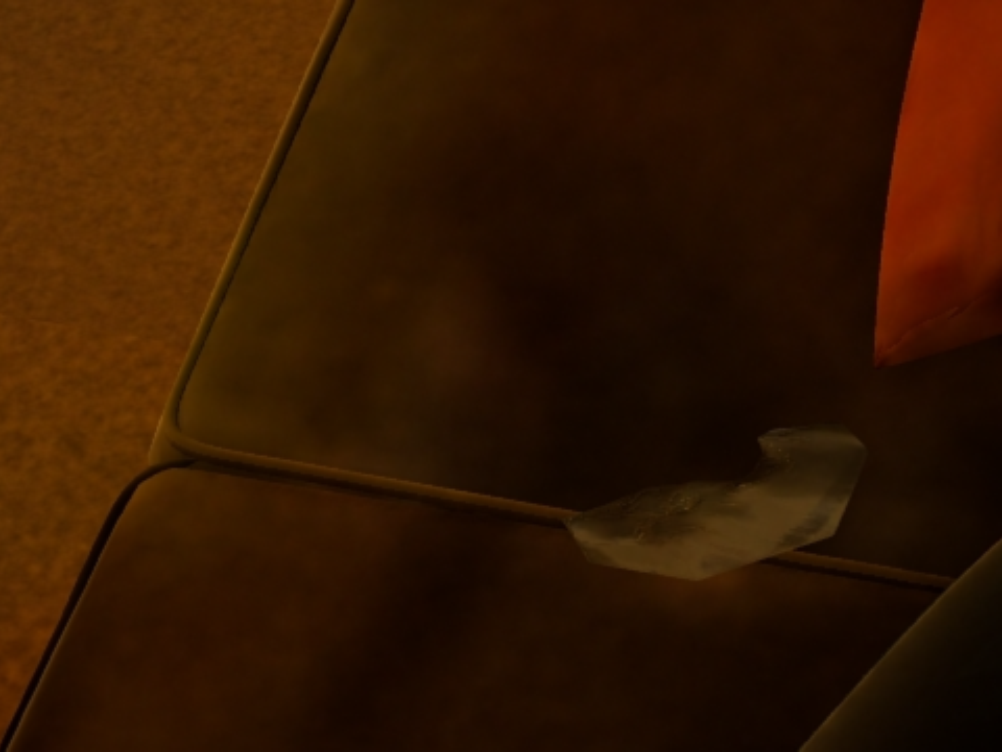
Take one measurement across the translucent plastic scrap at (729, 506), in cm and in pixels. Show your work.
Physical span ≈ 9.4 cm
Edge pixels: (584, 555), (864, 462)
Span in the image = √((864 − 584)² + (555 − 462)²) = 295 px
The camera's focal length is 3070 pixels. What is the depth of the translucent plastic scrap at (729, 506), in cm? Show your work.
Distance = focal length × physical span / span in the image = 3070 × 9.4 / 295 = 97.8 cm
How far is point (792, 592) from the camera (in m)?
0.955
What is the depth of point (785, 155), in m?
1.055
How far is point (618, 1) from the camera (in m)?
1.116
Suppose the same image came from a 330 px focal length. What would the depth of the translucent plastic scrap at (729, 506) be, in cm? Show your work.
Distance = focal length × physical span / span in the image = 330 × 9.4 / 295 = 10.5 cm
